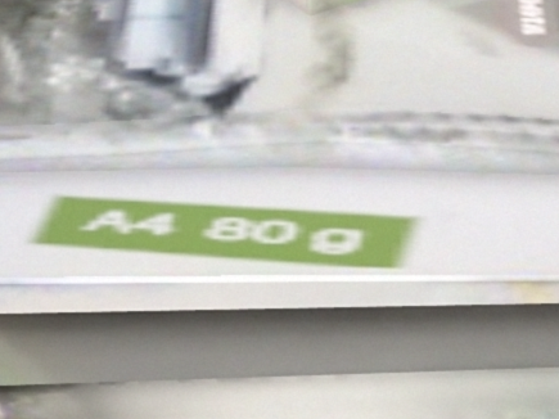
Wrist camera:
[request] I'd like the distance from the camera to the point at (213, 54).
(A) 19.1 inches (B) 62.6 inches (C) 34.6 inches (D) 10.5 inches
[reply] D
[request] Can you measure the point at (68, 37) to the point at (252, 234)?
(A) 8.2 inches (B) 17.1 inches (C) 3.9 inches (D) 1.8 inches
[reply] D
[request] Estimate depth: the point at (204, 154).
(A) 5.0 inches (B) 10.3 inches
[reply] B
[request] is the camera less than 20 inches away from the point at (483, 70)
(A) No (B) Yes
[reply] B
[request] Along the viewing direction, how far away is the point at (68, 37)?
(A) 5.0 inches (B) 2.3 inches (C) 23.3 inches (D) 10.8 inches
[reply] D
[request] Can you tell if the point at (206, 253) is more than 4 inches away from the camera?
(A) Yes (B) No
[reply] A
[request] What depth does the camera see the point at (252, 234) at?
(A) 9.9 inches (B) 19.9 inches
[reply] A
